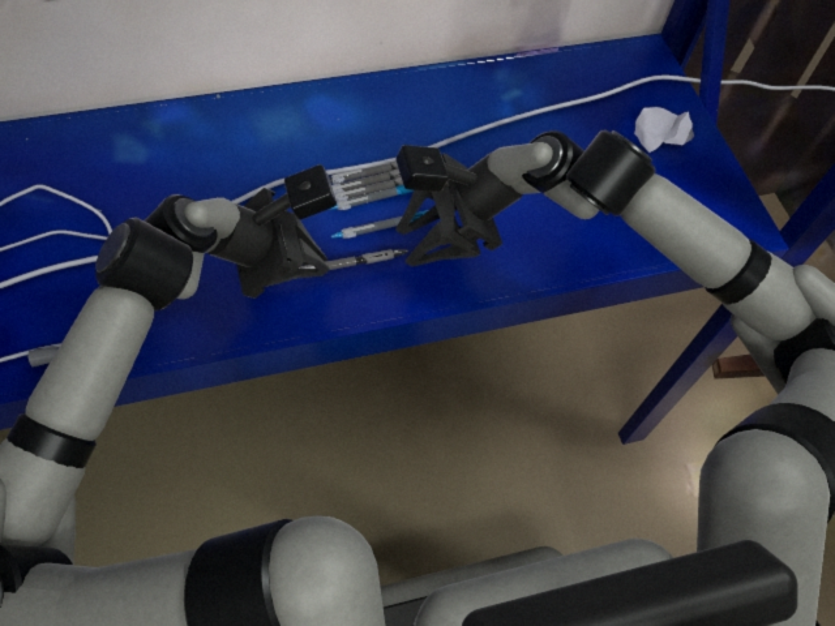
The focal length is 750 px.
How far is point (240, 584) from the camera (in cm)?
46.7
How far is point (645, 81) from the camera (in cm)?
106.1
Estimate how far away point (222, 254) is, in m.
0.741
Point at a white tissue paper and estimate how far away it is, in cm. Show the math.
Position in the image: (650, 128)
Opposite edges: (634, 133), (690, 120)
Span in the image = √((690 − 634)² + (133 − 120)²) = 57 px
Actual span ≈ 7.7 cm
Depth = focal length × actual span / span in the image = 750 × 7.7 / 57 = 101.3 cm
